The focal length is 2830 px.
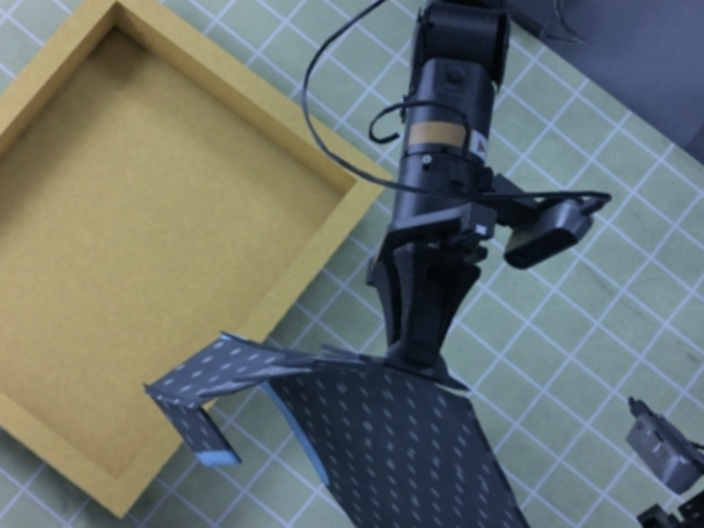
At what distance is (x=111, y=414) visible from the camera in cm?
236.6

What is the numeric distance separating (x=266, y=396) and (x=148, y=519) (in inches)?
5.72

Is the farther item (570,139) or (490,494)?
(570,139)

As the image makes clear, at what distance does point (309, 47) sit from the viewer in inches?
98.04

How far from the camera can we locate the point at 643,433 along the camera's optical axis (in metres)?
1.968

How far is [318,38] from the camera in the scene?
8.181ft

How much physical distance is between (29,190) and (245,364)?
0.353 metres

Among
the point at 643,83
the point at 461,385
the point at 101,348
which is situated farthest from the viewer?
the point at 643,83

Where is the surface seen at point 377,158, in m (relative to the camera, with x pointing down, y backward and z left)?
(-0.092, -2.466, -0.022)

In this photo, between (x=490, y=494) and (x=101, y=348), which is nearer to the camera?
(x=490, y=494)

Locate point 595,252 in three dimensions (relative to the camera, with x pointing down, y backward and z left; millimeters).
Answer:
(-10, -2460, -212)

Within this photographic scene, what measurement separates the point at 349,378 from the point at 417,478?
0.093 metres

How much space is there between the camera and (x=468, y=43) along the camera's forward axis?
188.8 centimetres

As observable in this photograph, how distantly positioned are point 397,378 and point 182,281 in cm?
49.5

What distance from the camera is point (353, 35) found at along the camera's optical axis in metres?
2.498

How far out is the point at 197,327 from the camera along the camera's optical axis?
94.36 inches

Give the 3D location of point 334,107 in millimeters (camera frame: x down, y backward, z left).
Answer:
(-137, -2476, 15)

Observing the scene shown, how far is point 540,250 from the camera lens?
1.879m

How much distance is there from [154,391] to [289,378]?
109mm

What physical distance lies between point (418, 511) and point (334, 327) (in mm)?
327

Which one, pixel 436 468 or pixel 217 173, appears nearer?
pixel 436 468

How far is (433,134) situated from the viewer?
73.39 inches

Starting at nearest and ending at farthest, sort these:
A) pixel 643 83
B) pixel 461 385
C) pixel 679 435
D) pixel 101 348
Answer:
pixel 461 385
pixel 679 435
pixel 101 348
pixel 643 83
